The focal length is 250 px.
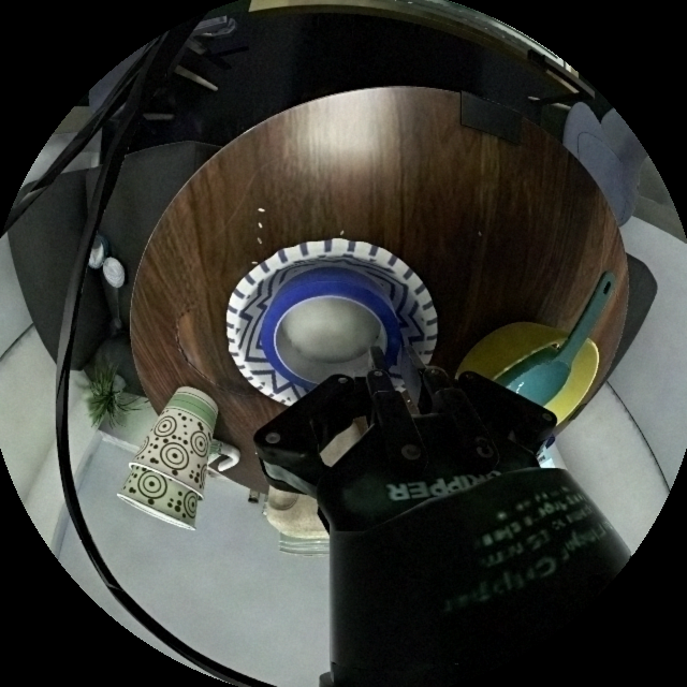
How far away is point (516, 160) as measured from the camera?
0.110 meters

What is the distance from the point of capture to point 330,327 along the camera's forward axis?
0.199m

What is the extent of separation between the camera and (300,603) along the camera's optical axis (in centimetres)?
54.4

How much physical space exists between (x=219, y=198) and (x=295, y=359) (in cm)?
13.6

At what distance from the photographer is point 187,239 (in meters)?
0.148

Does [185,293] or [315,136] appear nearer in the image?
[315,136]

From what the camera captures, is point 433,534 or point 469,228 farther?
point 469,228

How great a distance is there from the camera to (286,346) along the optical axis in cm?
19.1

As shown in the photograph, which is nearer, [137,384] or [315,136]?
[315,136]

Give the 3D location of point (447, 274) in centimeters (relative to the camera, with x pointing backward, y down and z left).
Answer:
(-17.0, -5.2, -7.8)

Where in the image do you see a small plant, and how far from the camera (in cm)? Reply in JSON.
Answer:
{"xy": [116, 385], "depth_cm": 84.3}

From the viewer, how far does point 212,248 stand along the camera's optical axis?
15.4 centimetres

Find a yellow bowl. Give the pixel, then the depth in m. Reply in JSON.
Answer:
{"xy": [502, 354], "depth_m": 0.154}

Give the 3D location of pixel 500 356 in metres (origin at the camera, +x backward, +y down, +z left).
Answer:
(-0.154, 0.010, -0.114)

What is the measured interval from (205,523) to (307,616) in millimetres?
563

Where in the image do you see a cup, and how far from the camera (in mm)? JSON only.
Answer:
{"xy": [179, 502], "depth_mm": 153}

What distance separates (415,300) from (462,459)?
10.1 centimetres

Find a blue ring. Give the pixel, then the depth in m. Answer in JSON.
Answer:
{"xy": [337, 280], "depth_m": 0.141}

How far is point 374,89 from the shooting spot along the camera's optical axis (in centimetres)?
9.1

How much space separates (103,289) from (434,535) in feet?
5.173

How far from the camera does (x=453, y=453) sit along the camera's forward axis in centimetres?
7.3
